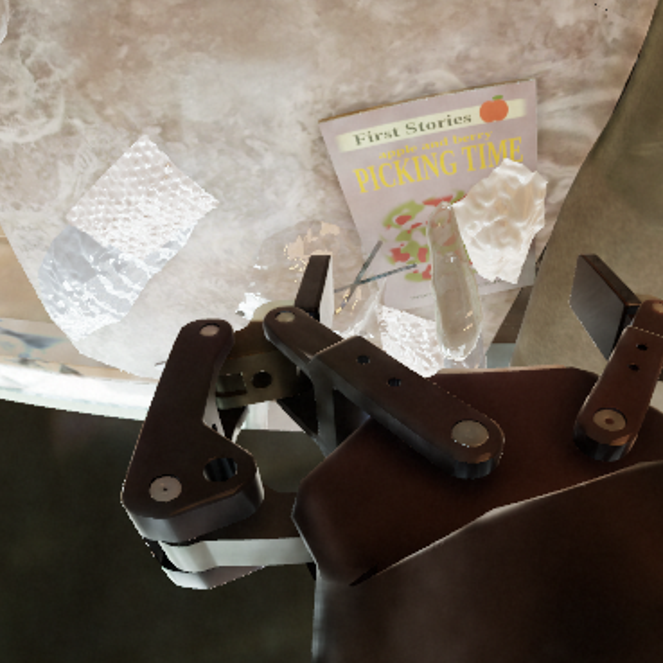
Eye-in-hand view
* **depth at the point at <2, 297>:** 35.4 inches
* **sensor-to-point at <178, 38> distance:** 9.7 inches
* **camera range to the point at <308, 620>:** 14.2 inches
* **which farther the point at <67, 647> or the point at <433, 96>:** the point at <67, 647>
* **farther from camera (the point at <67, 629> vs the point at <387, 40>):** the point at <67, 629>
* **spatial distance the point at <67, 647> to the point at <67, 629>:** 0.7 inches
